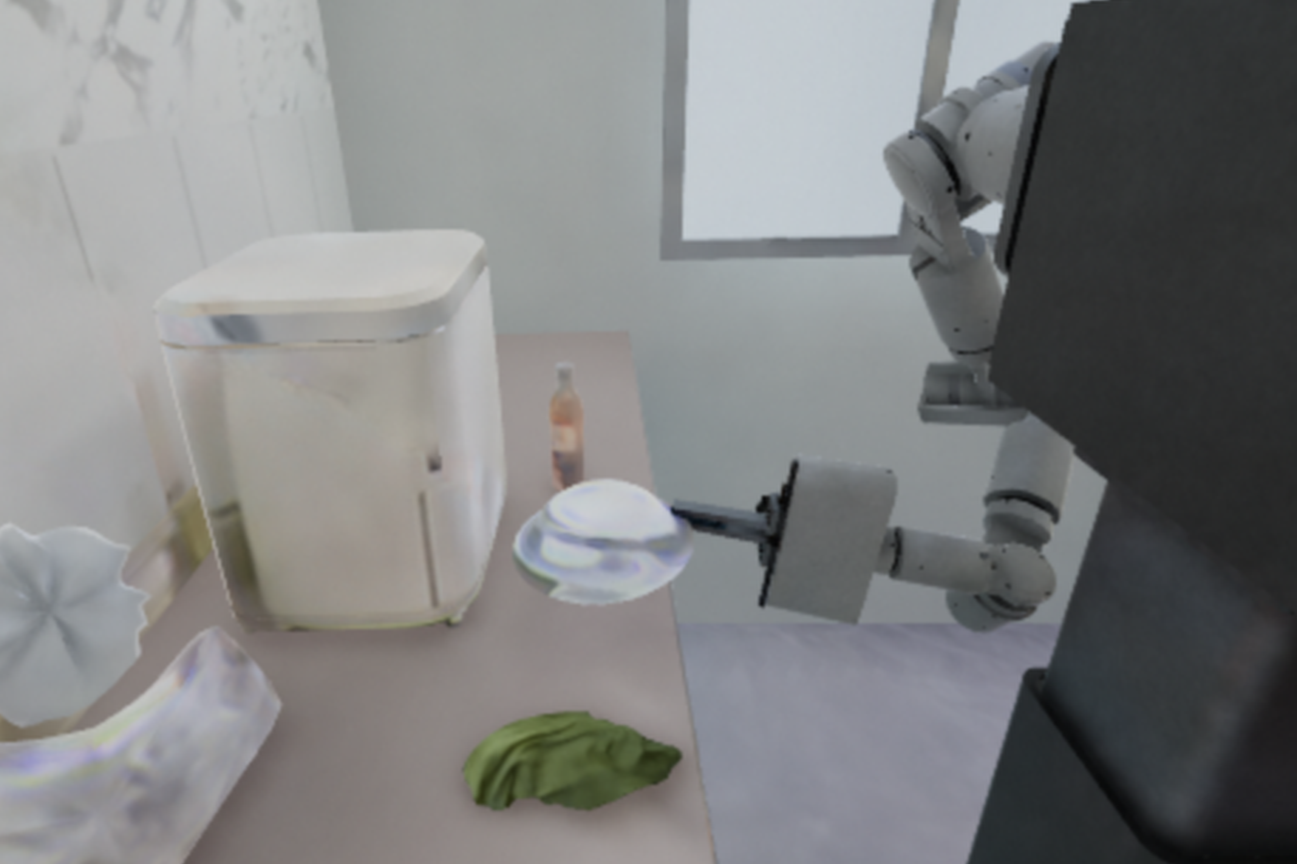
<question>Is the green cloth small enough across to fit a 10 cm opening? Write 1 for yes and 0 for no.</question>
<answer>1</answer>
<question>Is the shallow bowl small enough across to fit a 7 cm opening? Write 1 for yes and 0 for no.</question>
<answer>0</answer>
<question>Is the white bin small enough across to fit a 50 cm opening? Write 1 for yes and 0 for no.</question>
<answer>1</answer>
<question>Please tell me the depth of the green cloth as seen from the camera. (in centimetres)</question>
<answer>53.0 cm</answer>
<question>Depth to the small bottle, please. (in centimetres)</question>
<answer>87.5 cm</answer>
